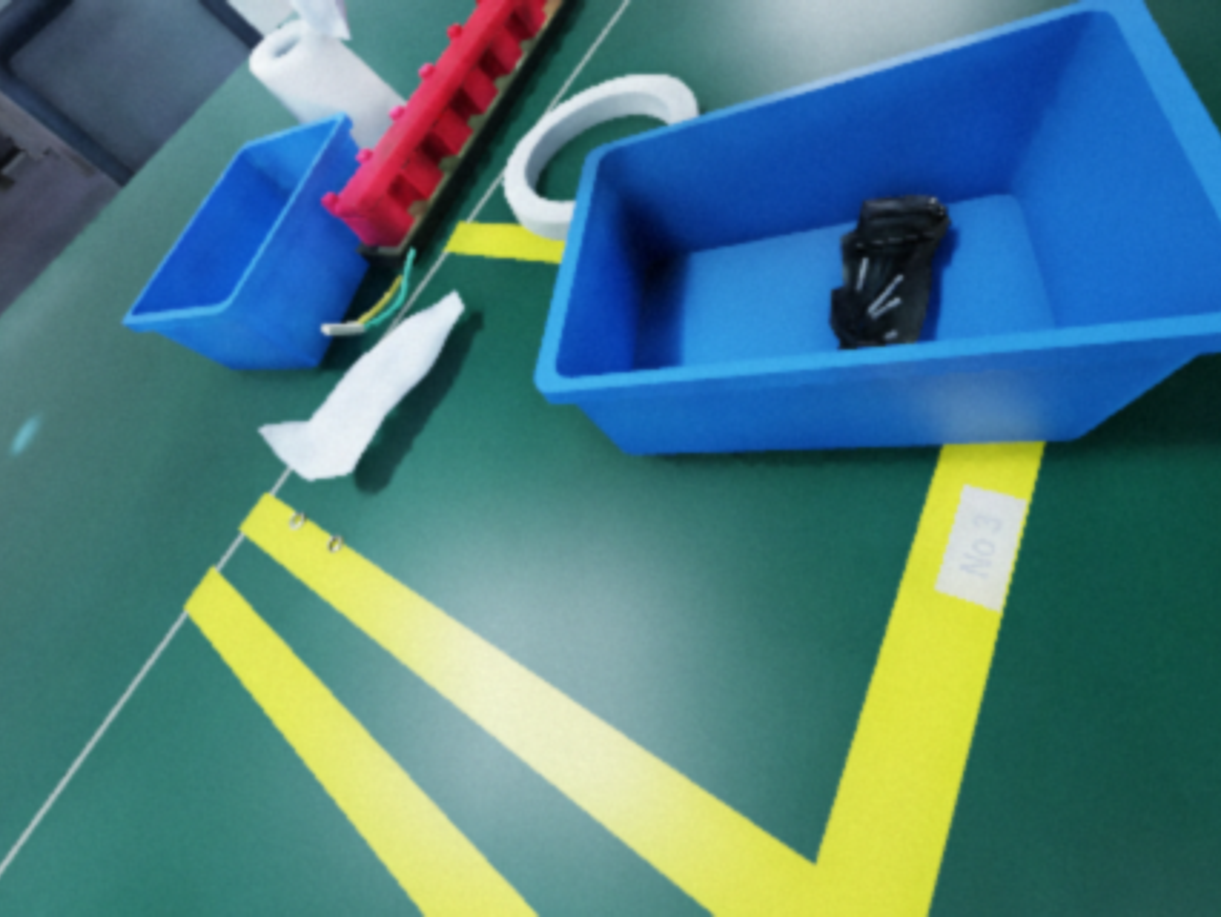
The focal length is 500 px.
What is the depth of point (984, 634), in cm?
11.7
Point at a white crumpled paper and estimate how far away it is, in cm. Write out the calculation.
Location: (331, 457)
Edge pixels: (286, 464), (440, 348)
Apparent size = √((440 - 286)² + (464 - 348)²) = 193 px
Physical size ≈ 7.9 cm
Distance from the camera = focal length × physical size / apparent size = 500 × 7.9 / 193 = 20.5 cm
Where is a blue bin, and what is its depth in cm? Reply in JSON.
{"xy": [1133, 199], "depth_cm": 11.2}
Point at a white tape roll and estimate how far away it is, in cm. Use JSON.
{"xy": [660, 93], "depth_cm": 24.3}
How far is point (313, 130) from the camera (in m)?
0.288
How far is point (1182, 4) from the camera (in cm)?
17.1
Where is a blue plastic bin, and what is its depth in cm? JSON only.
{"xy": [265, 262], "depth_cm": 23.7}
